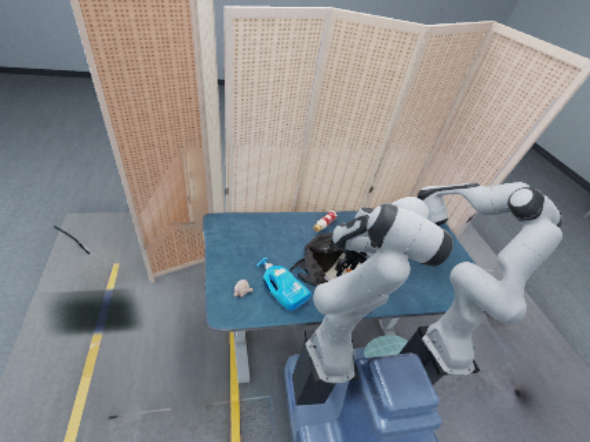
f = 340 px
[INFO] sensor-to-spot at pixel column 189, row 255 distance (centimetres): 236
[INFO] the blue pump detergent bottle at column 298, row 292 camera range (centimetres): 147
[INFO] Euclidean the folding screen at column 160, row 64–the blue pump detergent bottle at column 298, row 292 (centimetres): 121
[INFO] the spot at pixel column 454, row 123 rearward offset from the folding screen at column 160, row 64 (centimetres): 47
